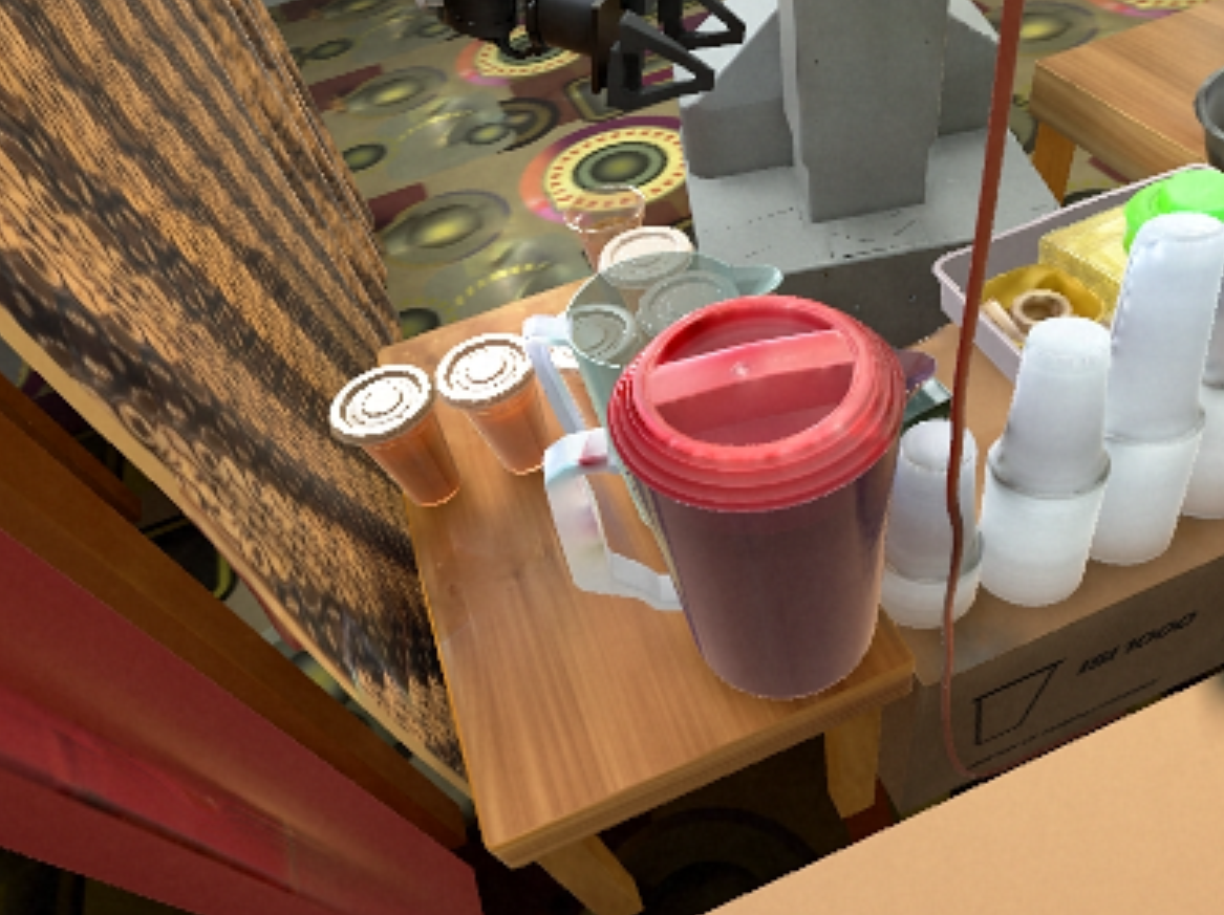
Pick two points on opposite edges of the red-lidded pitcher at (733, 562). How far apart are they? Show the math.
Real size ≈ 20.8 cm
Edge pixels: (566, 561), (883, 564)
Apparent size = √((883 − 566)² + (564 − 561)²) = 317 px
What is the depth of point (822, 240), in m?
1.110
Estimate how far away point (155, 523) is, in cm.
133.0
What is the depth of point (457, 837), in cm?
91.7
